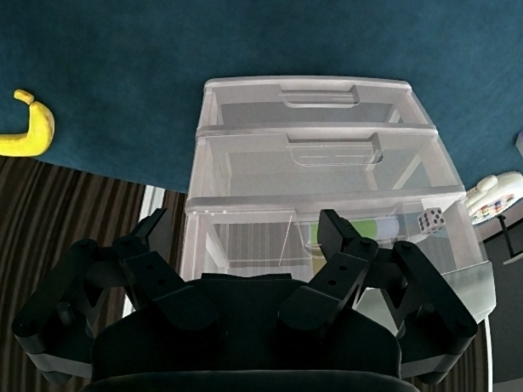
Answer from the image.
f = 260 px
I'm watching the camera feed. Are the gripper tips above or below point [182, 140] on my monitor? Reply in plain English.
The gripper tips appear below point [182, 140] in the picture.
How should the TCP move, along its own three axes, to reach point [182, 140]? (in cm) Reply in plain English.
Shift 7.3 centimeters to the left, 2.5 centimeters up and 16.3 centimeters forward.
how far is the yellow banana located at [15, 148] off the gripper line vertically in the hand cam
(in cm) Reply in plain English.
3.1 centimeters up in the wrist view.
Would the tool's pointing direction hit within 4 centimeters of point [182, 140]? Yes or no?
no
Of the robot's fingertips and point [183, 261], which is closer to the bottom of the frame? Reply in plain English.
Point [183, 261] is closer to the bottom edge than the robot's fingertips.
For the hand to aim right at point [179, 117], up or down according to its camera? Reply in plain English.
I'd say up.
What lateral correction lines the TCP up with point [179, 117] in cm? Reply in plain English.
Roughly 7.0 centimeters to the left.
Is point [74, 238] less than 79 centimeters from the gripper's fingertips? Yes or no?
yes
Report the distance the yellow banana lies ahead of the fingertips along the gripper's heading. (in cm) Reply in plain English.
The yellow banana is 12.1 centimeters ahead.
